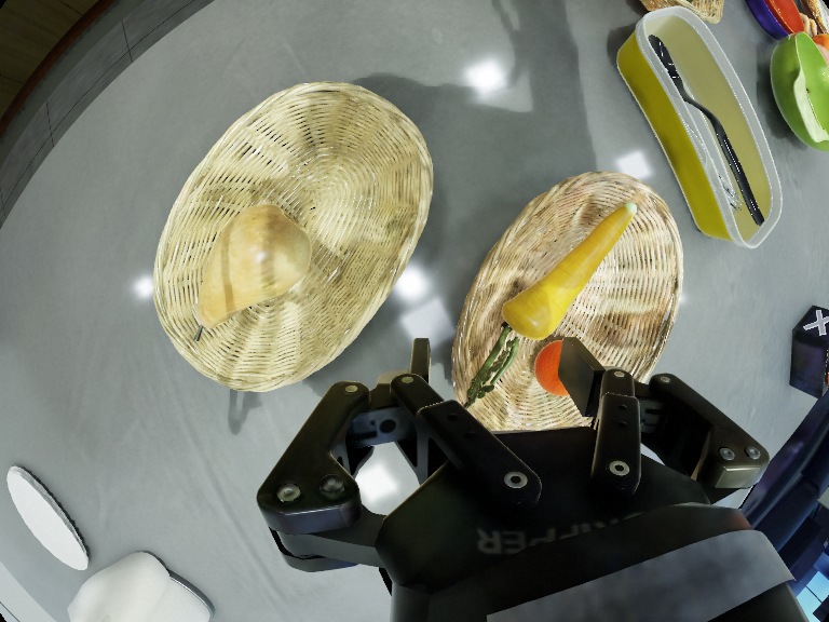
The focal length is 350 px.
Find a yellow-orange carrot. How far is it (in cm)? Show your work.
Location: (572, 274)
Endpoints: (529, 286), (562, 319)
Span in the image = √((562 − 529)² + (319 − 286)²) = 47 px
Actual span ≈ 3.4 cm
Distance from the camera = focal length × actual span ÷ span in the image = 350 × 3.4 ÷ 47 = 25.3 cm
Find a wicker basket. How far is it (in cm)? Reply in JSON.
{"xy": [394, 245], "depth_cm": 23.1}
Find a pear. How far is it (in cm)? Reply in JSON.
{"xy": [272, 246], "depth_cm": 20.1}
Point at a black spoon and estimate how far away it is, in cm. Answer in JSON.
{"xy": [730, 150], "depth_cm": 22.8}
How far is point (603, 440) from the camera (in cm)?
7.6
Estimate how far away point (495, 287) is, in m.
0.249
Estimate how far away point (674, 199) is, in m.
0.279
